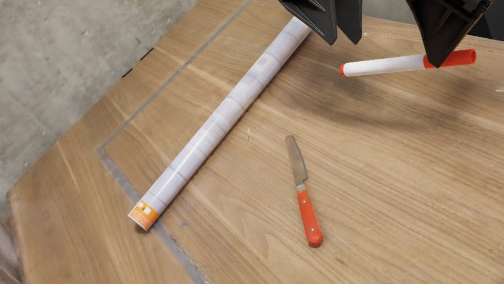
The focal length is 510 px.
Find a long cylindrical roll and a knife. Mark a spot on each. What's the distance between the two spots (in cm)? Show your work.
Long cylindrical roll: pixel (146, 206), depth ~ 78.6 cm
Knife: pixel (295, 158), depth ~ 69.9 cm
Gap across the image ~ 22.8 cm
Depth gap = 78.6 - 69.9 = 8.7 cm
Straight-line distance = sqrt(gap across the image**2 + depth gap**2) = sqrt(22.8**2 + 8.7**2) = 24.4 cm
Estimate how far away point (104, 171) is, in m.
1.02
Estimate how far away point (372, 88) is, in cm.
69.9
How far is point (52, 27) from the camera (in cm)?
118.6
